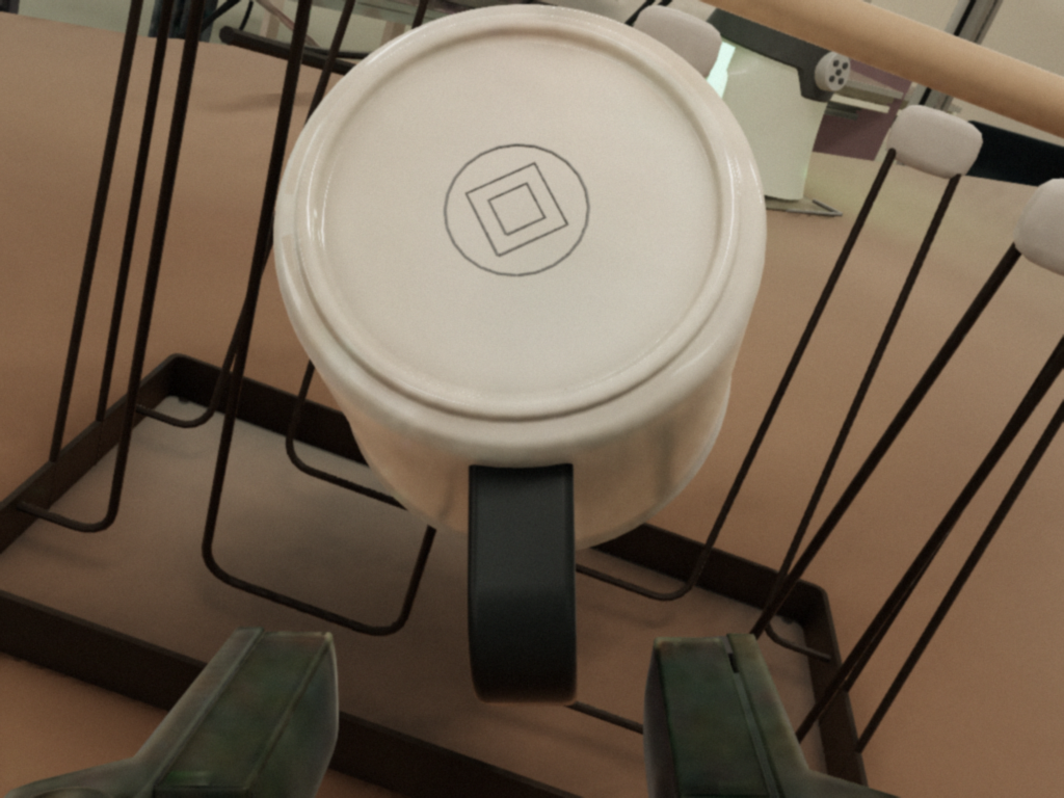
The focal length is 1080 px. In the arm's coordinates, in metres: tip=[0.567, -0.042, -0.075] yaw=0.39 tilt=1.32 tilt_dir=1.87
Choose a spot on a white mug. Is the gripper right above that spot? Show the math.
White mug: pixel (507, 247)
Spot straight below the gripper: (485, 699)
Offset right in the picture ≈ -0.020 m (measured parallel to the ground, though from here the point appears right of the landing spot)
Offset up in the picture ≈ 0.032 m
Picture right, in the arm's axes = (cos(yaw), sin(yaw)) = (cos(0.39), sin(0.39)) = (0.925, 0.380)
Picture up, in the arm's axes = (-sin(yaw), cos(yaw)) = (-0.380, 0.925)
Move = offset right × picture right + offset up × picture up = -0.020 × (0.925, 0.380) + 0.032 × (-0.380, 0.925) = (-0.031, 0.022) m
Target = tip + move = (0.567, -0.042) + (-0.031, 0.022) = (0.536, -0.020) m
Length of the move = √((-0.031)² + 0.022²) = 0.038 m
Lined up (within 0.02 m)? 0.038 ≥ 0.02, so no
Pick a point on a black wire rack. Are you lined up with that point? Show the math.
Black wire rack: pixel (135, 542)
Spot straight below the gripper: (485, 699)
Offset right in the picture ≈ -0.085 m
Offset up in the picture ≈ 0.096 m
Picture right, in the arm's axes = (cos(yaw), sin(yaw)) = (cos(0.39), sin(0.39)) = (0.925, 0.380)
Picture up, in the arm's axes = (-sin(yaw), cos(yaw)) = (-0.380, 0.925)
Move = offset right × picture right + offset up × picture up = -0.085 × (0.925, 0.380) + 0.096 × (-0.380, 0.925) = (-0.115, 0.057) m
Target = tip + move = (0.567, -0.042) + (-0.115, 0.057) = (0.452, 0.015) m
Length of the move = √((-0.115)² + 0.057²) = 0.128 m
Lined up (within 0.02 m)? 0.128 ≥ 0.02, so no
